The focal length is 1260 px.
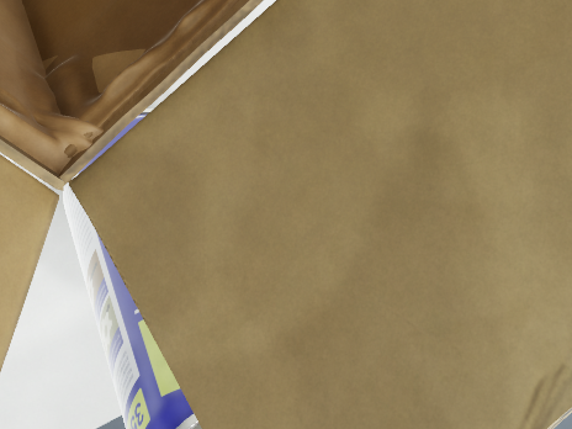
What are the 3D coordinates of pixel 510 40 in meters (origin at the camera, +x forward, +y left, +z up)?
(0.263, -0.048, 0.037)

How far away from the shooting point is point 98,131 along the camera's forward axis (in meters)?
0.307

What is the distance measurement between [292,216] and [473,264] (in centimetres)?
4.4

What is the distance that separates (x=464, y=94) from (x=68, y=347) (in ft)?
1.089

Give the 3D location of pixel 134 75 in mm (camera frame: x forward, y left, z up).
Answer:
(304, 36, 33)

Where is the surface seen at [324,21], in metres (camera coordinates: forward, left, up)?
(0.287, -0.009, 0.044)

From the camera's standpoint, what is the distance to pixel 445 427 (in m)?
0.250

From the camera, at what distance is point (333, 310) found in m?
0.268

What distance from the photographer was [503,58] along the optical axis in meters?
0.263

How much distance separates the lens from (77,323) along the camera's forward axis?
1.811ft

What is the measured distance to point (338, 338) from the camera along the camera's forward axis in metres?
0.266

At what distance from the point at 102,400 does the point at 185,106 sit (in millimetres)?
310

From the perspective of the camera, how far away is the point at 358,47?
0.922ft

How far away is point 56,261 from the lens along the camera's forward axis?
0.529 metres

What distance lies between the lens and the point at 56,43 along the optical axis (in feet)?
1.136
